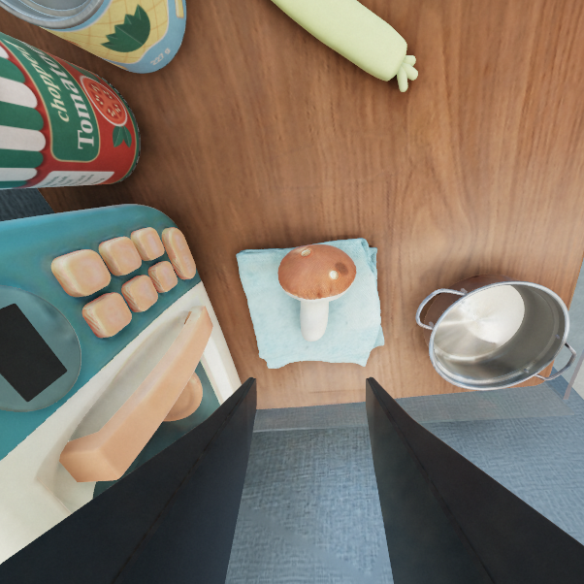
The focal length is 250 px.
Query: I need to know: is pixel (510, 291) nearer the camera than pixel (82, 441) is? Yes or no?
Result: no
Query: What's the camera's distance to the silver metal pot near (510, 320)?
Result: The depth is 194 mm.
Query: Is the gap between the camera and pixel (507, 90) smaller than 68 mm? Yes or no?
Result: no
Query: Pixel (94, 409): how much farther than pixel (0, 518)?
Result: 40 mm, approximately.
